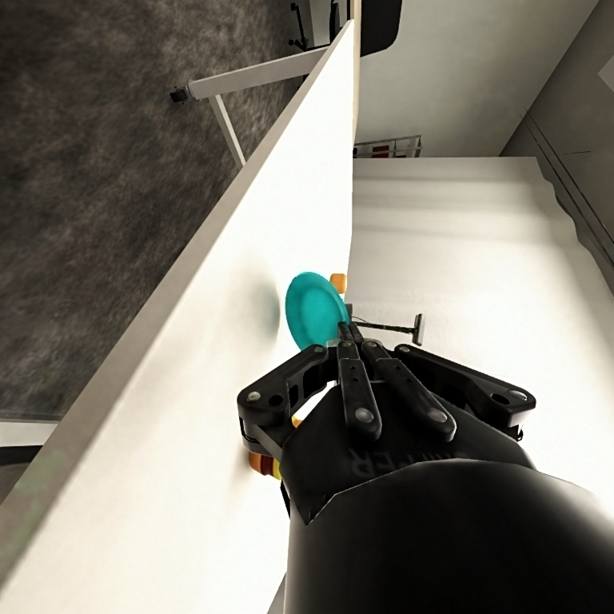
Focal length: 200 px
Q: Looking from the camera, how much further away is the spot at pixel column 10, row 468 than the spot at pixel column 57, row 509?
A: about 484 millimeters
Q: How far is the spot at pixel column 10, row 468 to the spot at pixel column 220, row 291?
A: about 981 millimeters
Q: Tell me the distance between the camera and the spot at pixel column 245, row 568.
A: about 193 millimeters
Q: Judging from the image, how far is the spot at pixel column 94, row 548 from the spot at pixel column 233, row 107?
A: about 1927 millimeters
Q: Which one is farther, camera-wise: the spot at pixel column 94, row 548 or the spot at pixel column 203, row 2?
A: the spot at pixel column 203, row 2
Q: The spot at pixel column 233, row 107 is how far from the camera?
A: about 1316 millimeters
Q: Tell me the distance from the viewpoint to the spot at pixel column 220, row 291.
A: about 131 millimeters
